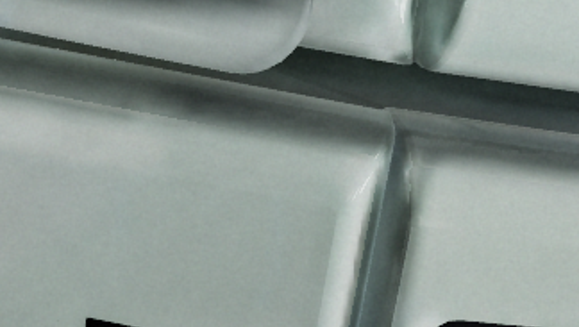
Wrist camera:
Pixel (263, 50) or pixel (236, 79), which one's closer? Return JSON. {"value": "pixel (263, 50)"}
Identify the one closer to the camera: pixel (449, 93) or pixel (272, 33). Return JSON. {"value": "pixel (272, 33)"}
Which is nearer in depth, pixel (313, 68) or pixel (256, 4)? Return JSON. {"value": "pixel (256, 4)"}
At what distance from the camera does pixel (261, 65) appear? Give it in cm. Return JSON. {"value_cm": 21.4}
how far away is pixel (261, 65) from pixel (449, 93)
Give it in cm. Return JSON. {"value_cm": 7.5}
